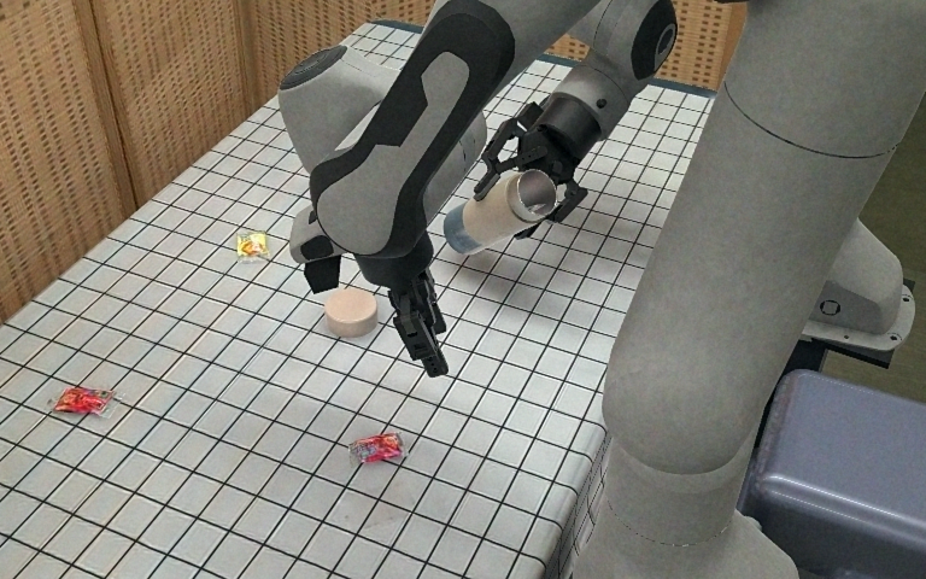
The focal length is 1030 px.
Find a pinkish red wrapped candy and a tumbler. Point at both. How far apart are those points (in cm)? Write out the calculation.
Pinkish red wrapped candy: pixel (357, 448), depth ≈ 109.0 cm
Tumbler: pixel (499, 208), depth ≈ 119.7 cm
Difference in the image plane ≈ 30.5 cm
Depth difference = 119.7 - 109.0 = 10.7 cm
Straight-line distance = √(difference in the image plane² + depth difference²) = √(30.5² + 10.7²) = 32.3 cm
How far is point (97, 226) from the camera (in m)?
1.751
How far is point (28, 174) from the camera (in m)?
1.573
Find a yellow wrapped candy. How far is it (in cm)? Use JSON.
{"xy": [251, 245], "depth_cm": 134.8}
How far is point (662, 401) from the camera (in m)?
0.650
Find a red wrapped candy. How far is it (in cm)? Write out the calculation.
Position in the image: (77, 402)
Edge pixels: (50, 397), (118, 405)
Size in pixels = √((118 - 50)² + (405 - 397)²) = 68 px
True size ≈ 7.7 cm
Depth = focal length · true size / size in pixels = 1030 · 7.7 / 68 = 116.6 cm
